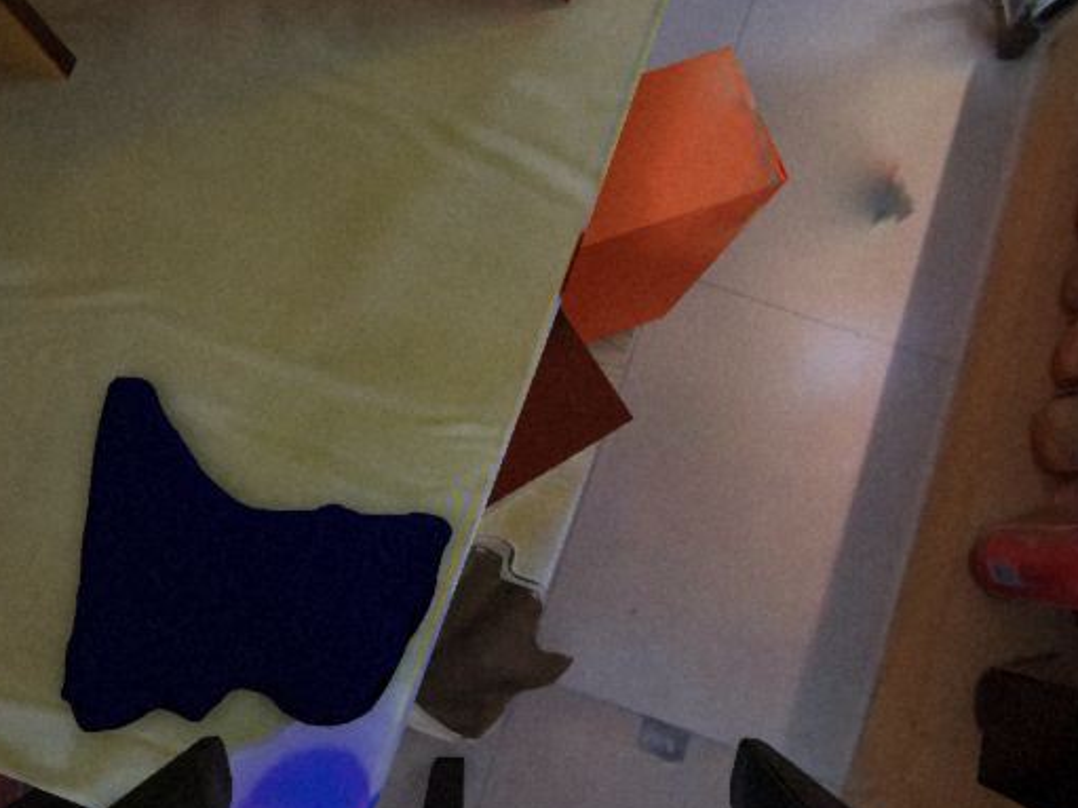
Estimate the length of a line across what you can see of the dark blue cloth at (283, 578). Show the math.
Real size ≈ 17.5 cm
Opposite edges: (80, 550), (432, 599)
Size in pixels = √((432 − 80)² + (599 − 550)²) = 355 px
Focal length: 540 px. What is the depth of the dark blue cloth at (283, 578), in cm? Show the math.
Distance = focal length × real size ÷ size in pixels = 540 × 17.5 ÷ 355 = 26.6 cm
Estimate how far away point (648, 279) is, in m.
0.502
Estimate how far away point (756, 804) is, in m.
0.085
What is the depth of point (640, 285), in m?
0.512
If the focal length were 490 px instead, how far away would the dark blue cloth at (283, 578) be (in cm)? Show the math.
Distance = focal length × real size ÷ size in pixels = 490 × 17.5 ÷ 355 = 24.2 cm
